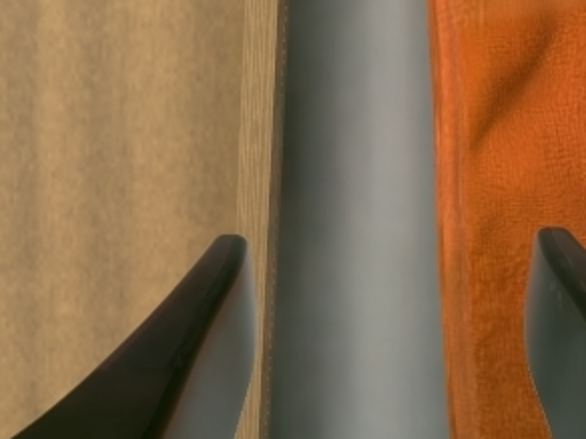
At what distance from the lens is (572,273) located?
0.098 metres

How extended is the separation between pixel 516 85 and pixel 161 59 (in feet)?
0.316

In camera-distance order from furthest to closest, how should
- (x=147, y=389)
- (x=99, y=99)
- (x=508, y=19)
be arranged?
(x=99, y=99) → (x=508, y=19) → (x=147, y=389)

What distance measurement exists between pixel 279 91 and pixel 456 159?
0.166 ft

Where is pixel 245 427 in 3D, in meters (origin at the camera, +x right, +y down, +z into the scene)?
(-0.011, 0.053, 0.190)

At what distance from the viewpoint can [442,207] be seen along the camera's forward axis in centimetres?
18.1

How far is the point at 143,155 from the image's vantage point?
0.193m

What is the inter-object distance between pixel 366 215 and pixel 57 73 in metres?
0.094

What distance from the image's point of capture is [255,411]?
7.42 inches

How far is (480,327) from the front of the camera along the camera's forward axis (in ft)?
0.604

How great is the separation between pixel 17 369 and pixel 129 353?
0.135m

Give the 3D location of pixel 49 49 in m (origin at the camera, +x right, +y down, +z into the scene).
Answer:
(-0.065, -0.047, 0.188)

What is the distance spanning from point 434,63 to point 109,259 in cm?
10.5

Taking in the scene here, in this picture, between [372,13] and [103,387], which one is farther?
[372,13]

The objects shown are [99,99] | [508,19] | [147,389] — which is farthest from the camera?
[99,99]

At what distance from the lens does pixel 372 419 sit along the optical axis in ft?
0.700

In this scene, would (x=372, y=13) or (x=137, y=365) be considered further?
(x=372, y=13)

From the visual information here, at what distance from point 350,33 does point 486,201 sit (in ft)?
0.198

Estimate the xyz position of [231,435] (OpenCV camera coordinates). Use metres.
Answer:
(-0.009, 0.033, 0.114)

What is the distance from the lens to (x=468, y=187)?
0.179 m

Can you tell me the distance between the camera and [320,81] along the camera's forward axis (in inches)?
7.51

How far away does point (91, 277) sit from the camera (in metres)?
0.203
